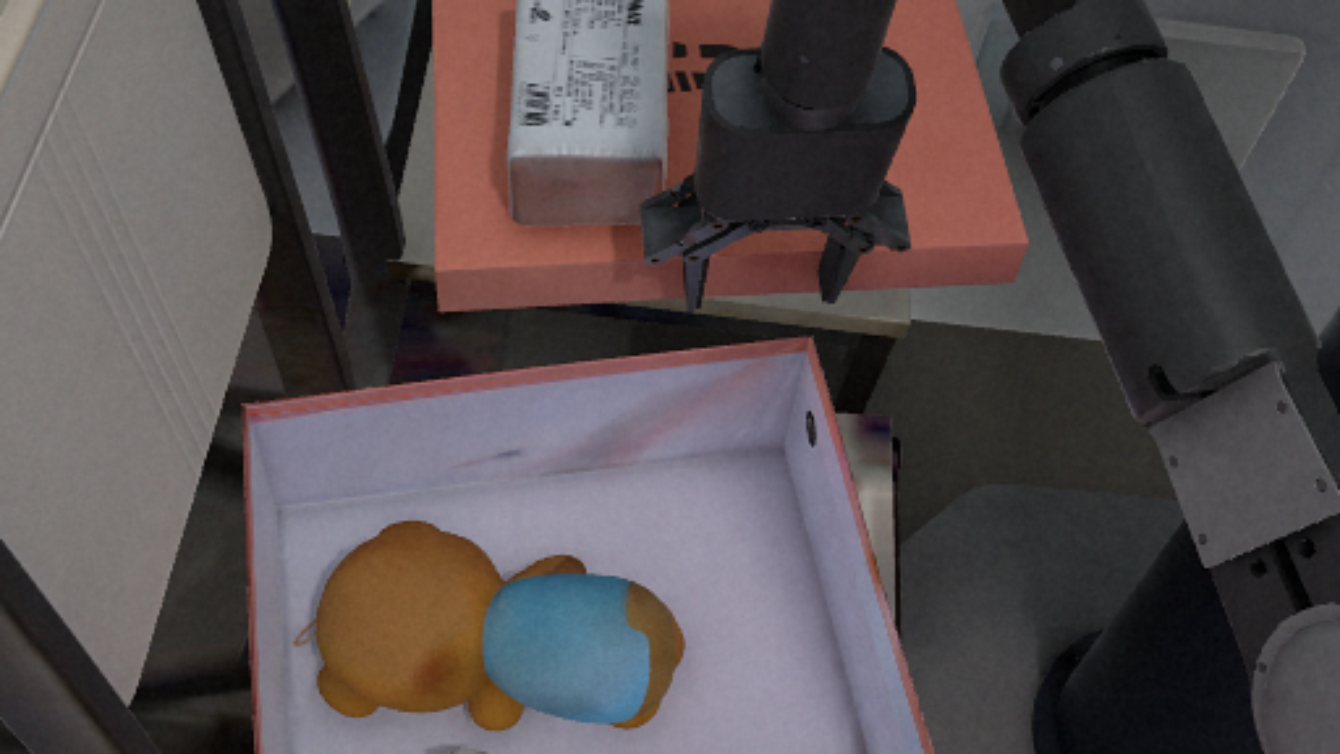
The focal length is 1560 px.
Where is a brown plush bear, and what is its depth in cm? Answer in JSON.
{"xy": [608, 645], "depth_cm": 81.4}
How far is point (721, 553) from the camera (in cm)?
93.8
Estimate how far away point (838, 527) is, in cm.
87.5
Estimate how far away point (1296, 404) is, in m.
0.46
